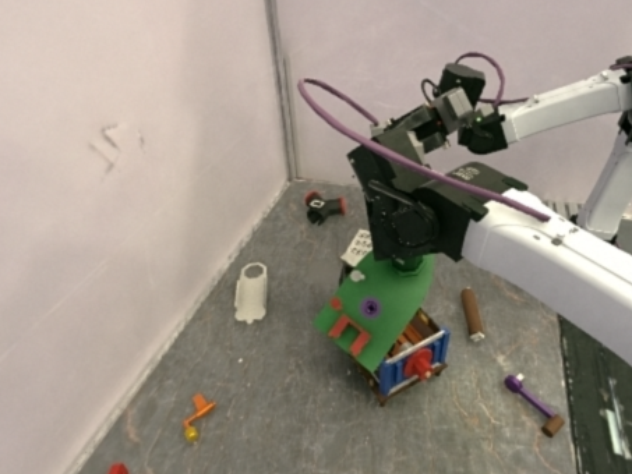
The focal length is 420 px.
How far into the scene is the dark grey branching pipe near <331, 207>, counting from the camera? 1107 millimeters.
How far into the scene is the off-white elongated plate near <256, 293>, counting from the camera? 931 millimeters.
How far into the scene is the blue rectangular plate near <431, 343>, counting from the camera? 684 millimeters.
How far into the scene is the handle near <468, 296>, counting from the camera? 852 millimeters.
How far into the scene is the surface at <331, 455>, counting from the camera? 663 millimeters.
